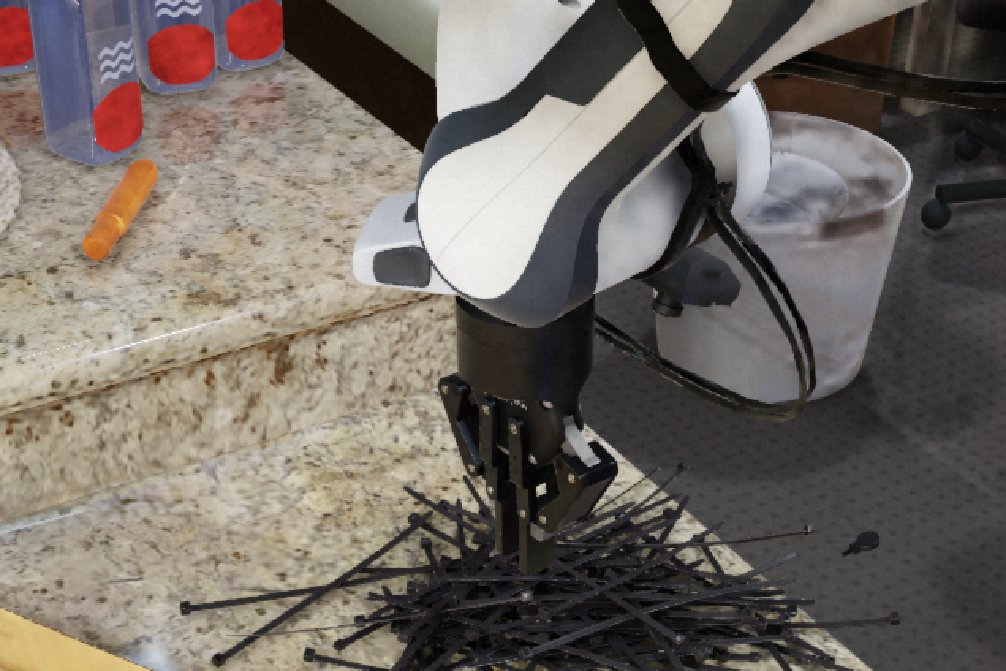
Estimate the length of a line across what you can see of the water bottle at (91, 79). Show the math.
Actual size ≈ 7.2 cm
Edges: (38, 85), (137, 75)
Size in the image = √((137 − 38)² + (85 − 75)²) = 100 px
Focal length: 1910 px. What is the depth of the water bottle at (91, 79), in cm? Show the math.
Distance = focal length × actual size ÷ size in the image = 1910 × 7.2 ÷ 100 = 137.5 cm
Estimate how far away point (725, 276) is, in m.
1.023
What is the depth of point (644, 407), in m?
2.992
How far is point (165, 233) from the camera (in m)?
1.356
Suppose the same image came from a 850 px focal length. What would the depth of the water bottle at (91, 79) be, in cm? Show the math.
Distance = focal length × actual size ÷ size in the image = 850 × 7.2 ÷ 100 = 61.2 cm
